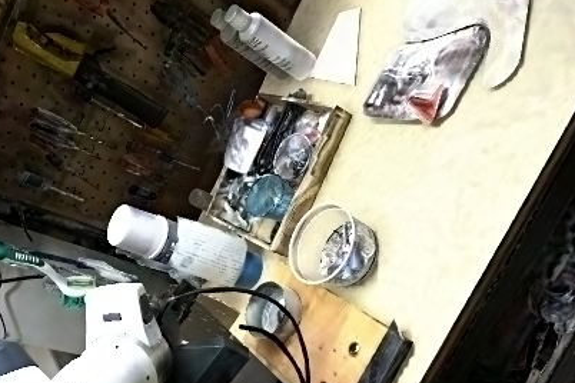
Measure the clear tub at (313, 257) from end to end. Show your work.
Real span: about 12.2 cm
Edge pixels: (297, 223), (364, 278)
Span in pixels = sqrt((364 - 297)^2 + (278 - 223)^2) = 87 px
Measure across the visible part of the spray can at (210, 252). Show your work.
Real span: about 8.0 cm
Edge pixels: (201, 278), (219, 230)
Span in pixels = sqrt((219 - 201)^2 + (278 - 230)^2) = 51 px
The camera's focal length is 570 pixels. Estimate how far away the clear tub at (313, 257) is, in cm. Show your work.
Depth = focal length * real span / span in pixels = 570 * 12.2 / 87 = 79.9 cm
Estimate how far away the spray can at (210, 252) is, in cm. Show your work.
Depth = focal length * real span / span in pixels = 570 * 8.0 / 51 = 89.4 cm
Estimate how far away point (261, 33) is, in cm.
90.4
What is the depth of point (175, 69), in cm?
102.6
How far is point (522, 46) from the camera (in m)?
0.68
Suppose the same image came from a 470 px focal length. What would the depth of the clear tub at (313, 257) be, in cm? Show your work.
Depth = focal length * real span / span in pixels = 470 * 12.2 / 87 = 65.9 cm
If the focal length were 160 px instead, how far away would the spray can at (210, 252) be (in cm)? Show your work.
Depth = focal length * real span / span in pixels = 160 * 8.0 / 51 = 25.1 cm
